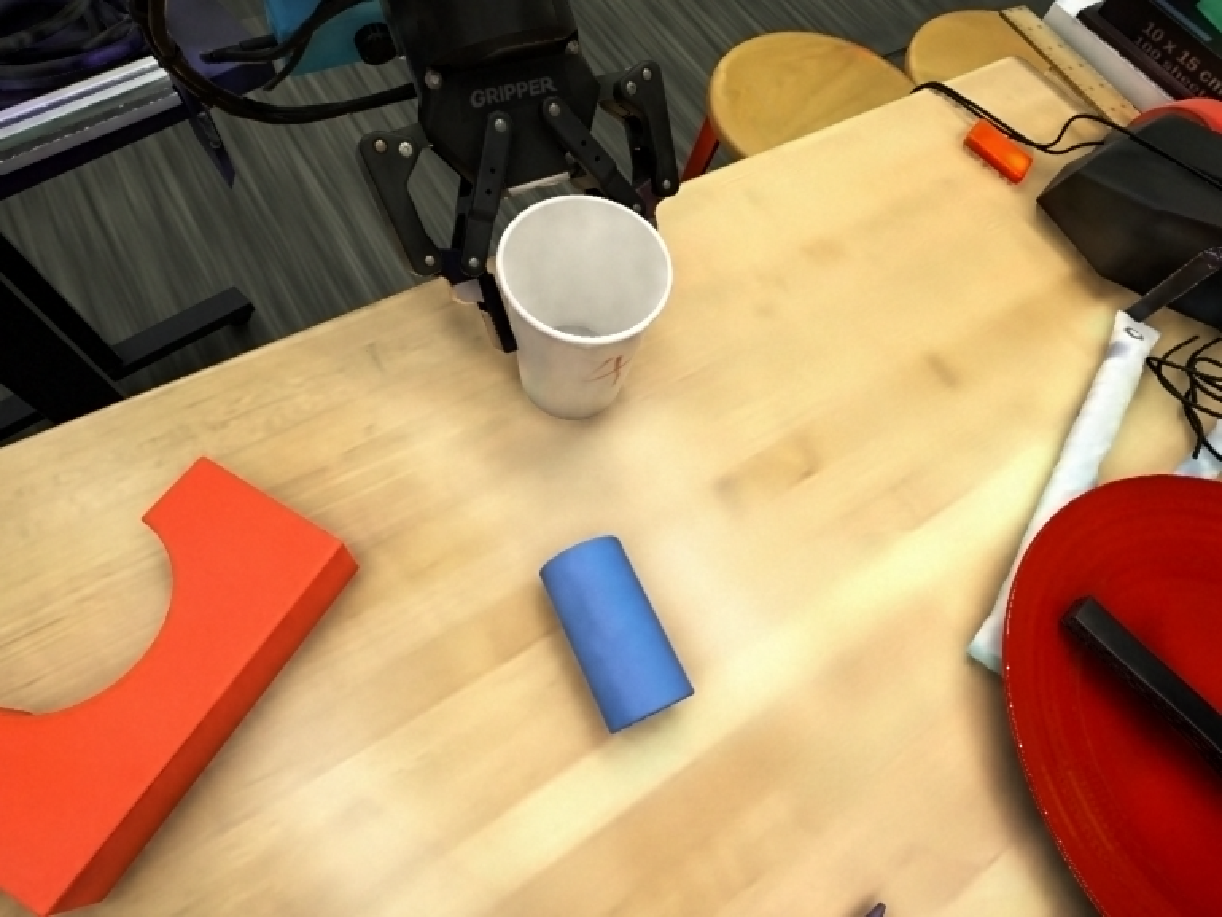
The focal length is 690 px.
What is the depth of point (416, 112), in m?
1.839
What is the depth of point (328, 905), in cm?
26.5
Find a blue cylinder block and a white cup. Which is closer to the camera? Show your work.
Blue cylinder block: pixel (595, 612), depth ≈ 28.9 cm
White cup: pixel (549, 279), depth ≈ 35.3 cm
Compare the depths: 28.9 < 35.3
Closer: blue cylinder block
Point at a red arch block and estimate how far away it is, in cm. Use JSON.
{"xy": [180, 706], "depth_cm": 25.5}
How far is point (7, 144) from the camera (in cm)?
48.5
